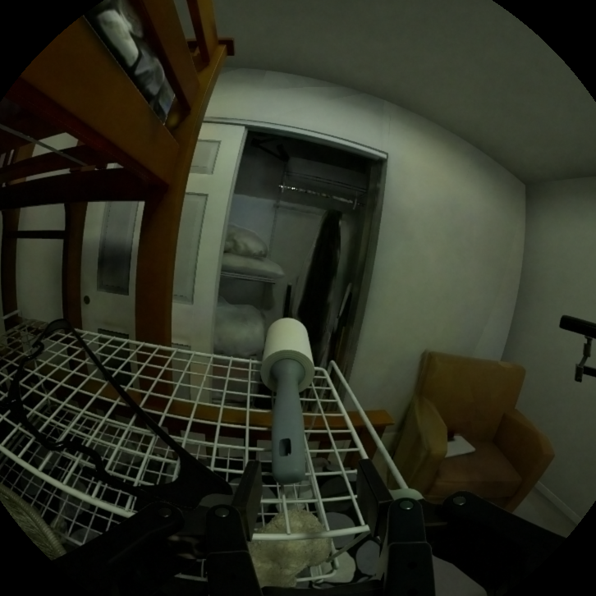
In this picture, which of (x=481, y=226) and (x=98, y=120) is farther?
(x=481, y=226)

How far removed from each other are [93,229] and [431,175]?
82.31 inches

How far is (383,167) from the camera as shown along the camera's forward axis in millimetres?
1235

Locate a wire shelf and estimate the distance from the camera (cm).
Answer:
(298, 537), 10.8 cm

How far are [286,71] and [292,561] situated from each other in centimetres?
184.5

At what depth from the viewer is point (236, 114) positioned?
1.06 meters

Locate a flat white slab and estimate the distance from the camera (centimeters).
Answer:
(454,442), 111.3 centimeters

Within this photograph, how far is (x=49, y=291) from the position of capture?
943mm

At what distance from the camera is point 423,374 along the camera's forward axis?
139.0cm

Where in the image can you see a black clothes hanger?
[180,497]

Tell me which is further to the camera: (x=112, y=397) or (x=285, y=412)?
(x=112, y=397)

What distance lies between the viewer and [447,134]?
1252 mm

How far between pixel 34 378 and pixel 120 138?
2.492 feet

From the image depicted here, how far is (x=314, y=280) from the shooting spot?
171.9 centimetres

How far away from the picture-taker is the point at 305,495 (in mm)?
446

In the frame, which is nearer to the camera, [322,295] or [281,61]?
[281,61]

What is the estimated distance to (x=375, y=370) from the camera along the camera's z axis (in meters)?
1.45

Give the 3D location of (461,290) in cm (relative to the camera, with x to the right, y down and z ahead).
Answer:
(114.0, -5.8, 145.9)

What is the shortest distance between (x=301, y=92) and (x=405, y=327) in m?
1.56

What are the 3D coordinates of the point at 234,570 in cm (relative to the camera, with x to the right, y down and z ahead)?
(-1.5, 6.3, 3.0)
